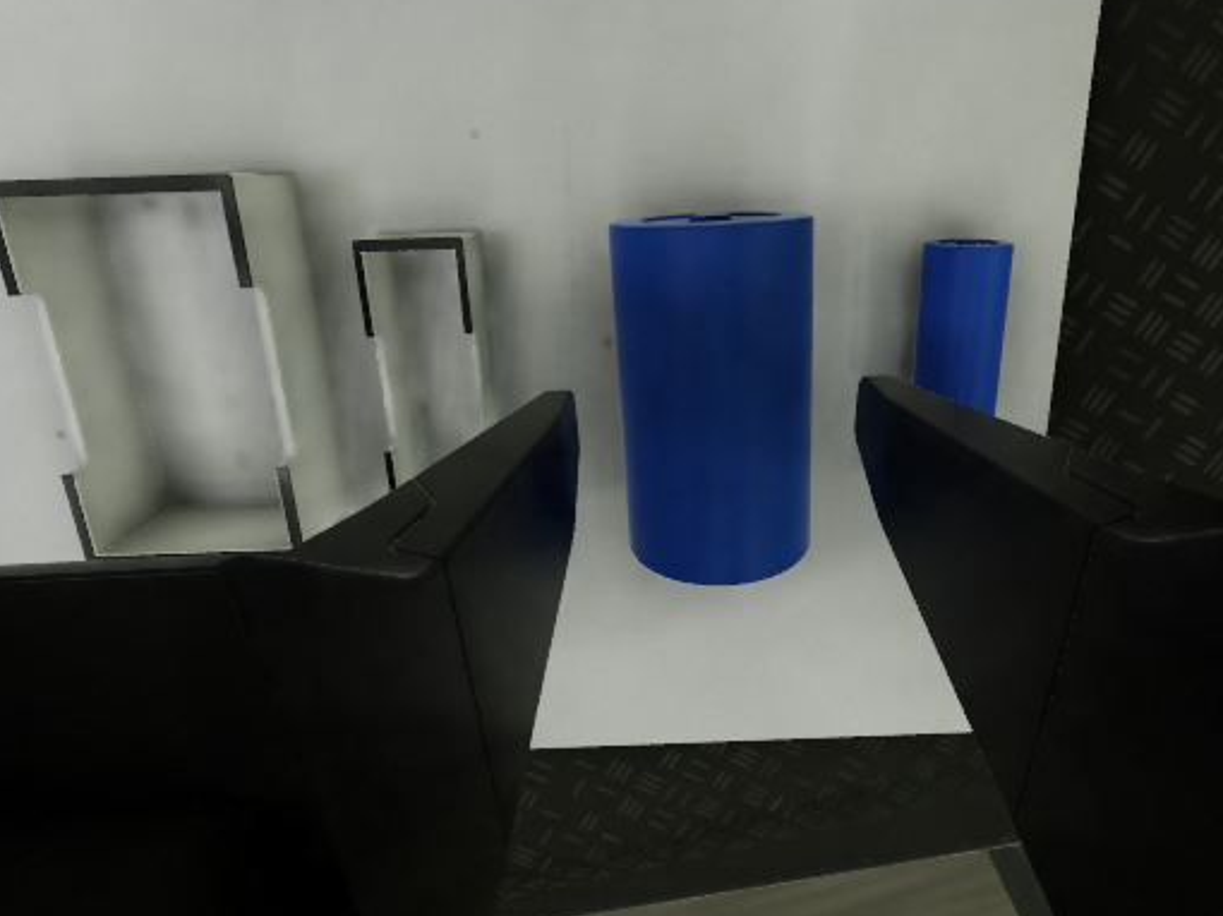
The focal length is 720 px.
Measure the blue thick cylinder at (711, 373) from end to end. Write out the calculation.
True size ≈ 6.0 cm
Edge pixels: (711, 211), (711, 584)
Size in the image = 584 − 211 = 373 px
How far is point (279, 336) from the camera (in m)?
0.122
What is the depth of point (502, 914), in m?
0.208
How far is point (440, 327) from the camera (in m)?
0.137
